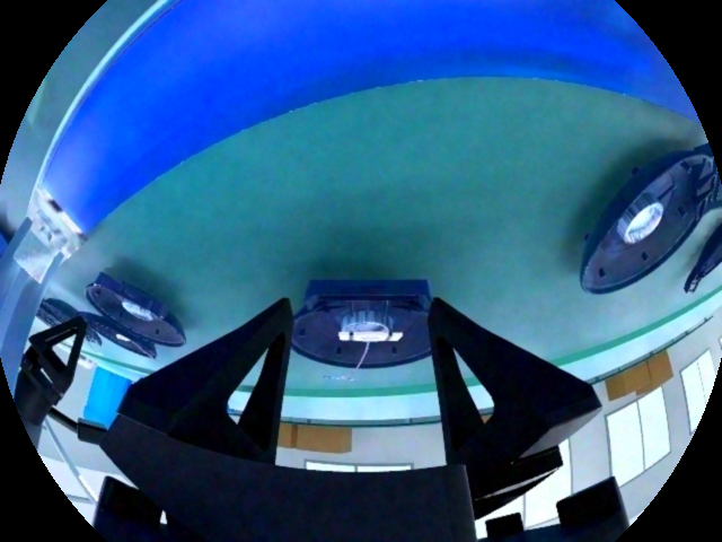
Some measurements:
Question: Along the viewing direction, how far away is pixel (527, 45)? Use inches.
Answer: 1.3

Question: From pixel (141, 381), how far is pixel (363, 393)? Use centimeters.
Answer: 39.2

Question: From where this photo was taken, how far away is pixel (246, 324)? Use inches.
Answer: 3.0

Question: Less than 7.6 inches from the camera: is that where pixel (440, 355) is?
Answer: Yes.

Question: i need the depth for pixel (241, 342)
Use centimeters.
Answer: 6.4

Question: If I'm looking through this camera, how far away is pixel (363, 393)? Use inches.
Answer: 15.2

